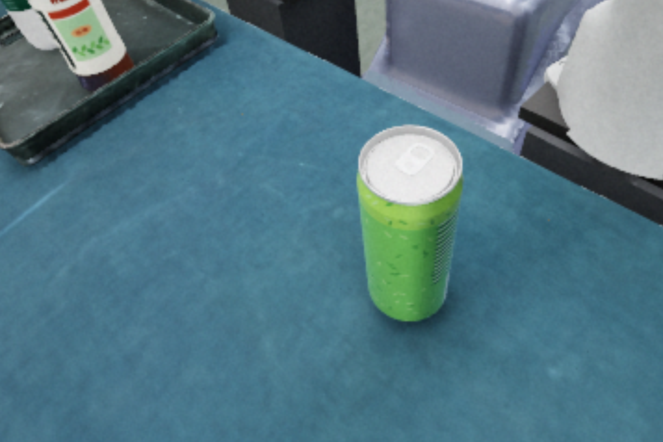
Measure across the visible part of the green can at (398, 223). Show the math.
Actual size ≈ 5.1 cm
Endpoints: (362, 223), (456, 223)
Apparent size = 456 - 362 = 94 px
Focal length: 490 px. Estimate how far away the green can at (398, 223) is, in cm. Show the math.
Depth = focal length * actual size / apparent size = 490 * 5.1 / 94 = 26.6 cm
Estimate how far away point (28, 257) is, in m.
0.44
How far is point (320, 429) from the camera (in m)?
0.32
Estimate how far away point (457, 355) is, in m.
0.33
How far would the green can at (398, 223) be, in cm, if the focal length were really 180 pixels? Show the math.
Depth = focal length * actual size / apparent size = 180 * 5.1 / 94 = 9.8 cm
